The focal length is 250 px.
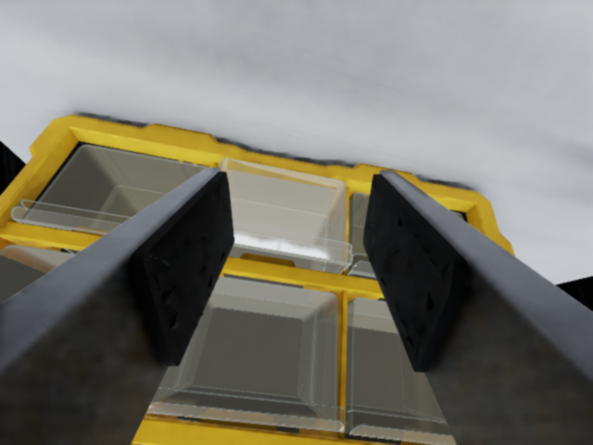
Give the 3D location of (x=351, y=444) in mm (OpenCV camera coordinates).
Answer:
(31, 124, 143)

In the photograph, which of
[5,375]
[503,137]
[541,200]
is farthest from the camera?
[541,200]

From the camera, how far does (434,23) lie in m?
0.140

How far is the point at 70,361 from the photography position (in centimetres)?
2.6

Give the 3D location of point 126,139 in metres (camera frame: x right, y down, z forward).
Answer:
(-0.142, -0.069, 0.212)

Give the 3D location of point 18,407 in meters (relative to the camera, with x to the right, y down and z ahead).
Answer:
(-0.023, 0.015, 0.021)

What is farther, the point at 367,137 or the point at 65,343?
the point at 367,137

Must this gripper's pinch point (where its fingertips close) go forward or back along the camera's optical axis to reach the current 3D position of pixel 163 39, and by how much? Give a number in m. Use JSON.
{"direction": "forward", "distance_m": 0.085}

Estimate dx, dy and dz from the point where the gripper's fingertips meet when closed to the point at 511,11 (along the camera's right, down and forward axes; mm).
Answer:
(111, -105, 53)

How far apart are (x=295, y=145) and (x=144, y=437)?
220mm

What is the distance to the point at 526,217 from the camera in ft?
0.927

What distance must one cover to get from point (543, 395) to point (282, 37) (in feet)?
0.611

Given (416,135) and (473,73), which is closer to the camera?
(473,73)

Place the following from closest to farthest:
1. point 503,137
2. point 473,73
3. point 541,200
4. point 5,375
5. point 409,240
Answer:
point 5,375 < point 409,240 < point 473,73 < point 503,137 < point 541,200

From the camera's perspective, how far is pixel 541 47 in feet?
0.472

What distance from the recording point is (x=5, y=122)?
0.246m

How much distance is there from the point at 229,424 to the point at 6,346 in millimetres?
160

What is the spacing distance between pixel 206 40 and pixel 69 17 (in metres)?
0.085

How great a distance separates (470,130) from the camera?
7.69 inches

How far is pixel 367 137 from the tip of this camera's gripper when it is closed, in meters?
0.161

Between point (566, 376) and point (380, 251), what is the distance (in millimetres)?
43

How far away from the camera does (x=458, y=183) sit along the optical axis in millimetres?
248

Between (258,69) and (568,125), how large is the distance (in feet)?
0.735

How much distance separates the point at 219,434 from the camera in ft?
0.448

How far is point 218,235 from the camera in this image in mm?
65

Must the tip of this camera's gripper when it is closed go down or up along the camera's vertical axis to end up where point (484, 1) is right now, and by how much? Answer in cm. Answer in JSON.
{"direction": "up", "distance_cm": 10.9}

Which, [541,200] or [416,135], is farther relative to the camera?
[541,200]
